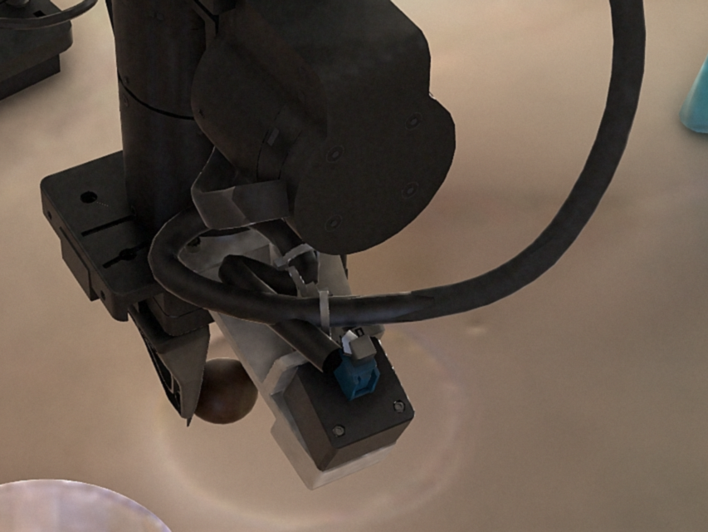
Camera-wise, pixel (x=354, y=194) or pixel (x=64, y=411), which is closer? -> pixel (x=354, y=194)
Give me the depth of pixel (x=645, y=128). (in centimeters) -> 117.5 cm
Am I right that pixel (x=10, y=502) is closer to the camera than pixel (x=280, y=250), or not? Yes or no? -> no
Distance between pixel (x=64, y=411) and pixel (x=280, y=250) please
(in centimeters) -> 26.9 cm
